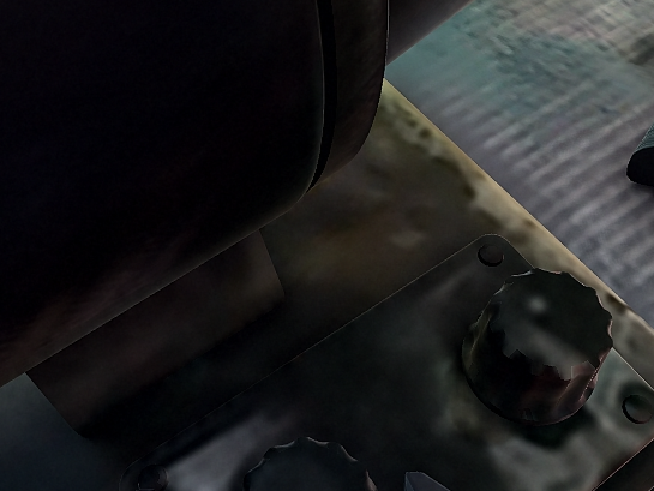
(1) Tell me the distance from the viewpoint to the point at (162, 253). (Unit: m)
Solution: I'd say 0.085 m.
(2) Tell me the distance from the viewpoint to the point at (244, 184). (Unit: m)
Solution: I'd say 0.084 m.
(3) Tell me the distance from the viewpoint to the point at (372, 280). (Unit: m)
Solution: I'd say 0.171 m.
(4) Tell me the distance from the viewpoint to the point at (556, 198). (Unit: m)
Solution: I'd say 0.255 m.
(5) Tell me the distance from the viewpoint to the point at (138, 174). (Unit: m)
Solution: I'd say 0.070 m.
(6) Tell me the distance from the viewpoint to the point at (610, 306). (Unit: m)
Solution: I'd say 0.166 m.
